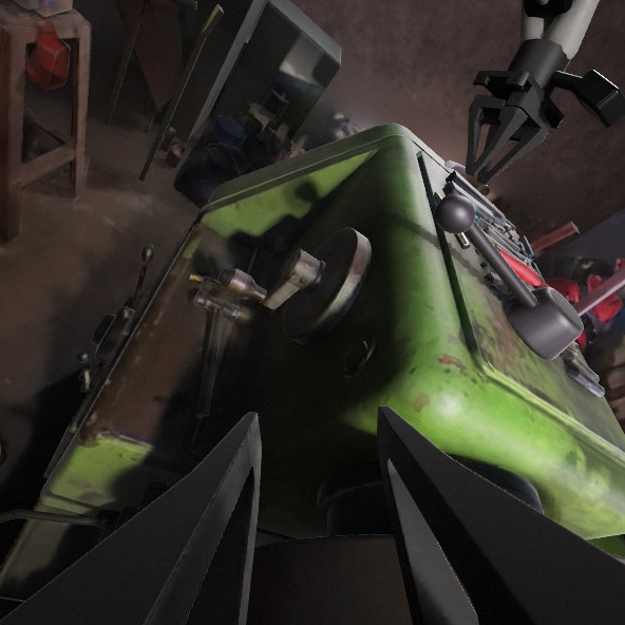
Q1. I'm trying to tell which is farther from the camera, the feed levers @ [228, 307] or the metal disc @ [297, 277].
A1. the feed levers

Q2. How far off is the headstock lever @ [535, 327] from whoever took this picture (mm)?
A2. 391mm

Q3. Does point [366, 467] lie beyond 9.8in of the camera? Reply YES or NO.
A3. YES

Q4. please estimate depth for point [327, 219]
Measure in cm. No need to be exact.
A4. 70cm

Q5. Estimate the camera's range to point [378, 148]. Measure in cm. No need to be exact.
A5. 65cm

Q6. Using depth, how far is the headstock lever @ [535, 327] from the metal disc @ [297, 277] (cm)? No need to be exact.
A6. 28cm

